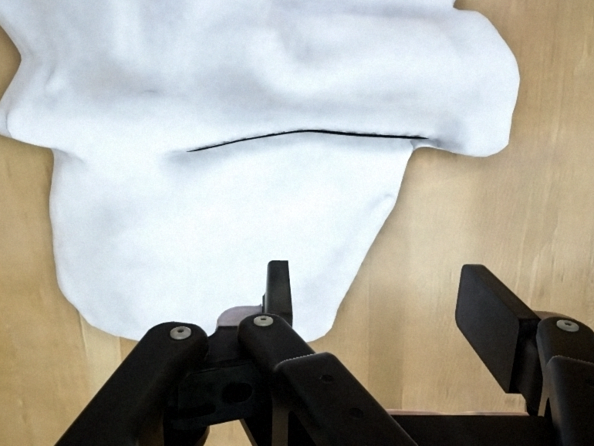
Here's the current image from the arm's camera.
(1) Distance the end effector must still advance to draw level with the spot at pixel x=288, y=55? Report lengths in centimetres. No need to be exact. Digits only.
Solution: 10
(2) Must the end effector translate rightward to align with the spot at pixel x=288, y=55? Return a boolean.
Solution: false
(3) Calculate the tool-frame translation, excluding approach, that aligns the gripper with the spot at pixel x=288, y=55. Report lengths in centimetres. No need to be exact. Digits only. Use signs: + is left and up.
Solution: (2, 7)
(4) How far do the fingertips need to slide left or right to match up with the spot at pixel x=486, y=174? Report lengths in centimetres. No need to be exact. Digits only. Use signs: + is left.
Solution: -11
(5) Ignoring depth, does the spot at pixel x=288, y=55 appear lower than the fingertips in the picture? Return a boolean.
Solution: false
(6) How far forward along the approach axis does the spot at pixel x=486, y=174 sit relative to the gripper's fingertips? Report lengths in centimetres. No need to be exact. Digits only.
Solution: 18
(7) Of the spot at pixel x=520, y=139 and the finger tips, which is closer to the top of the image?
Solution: the spot at pixel x=520, y=139
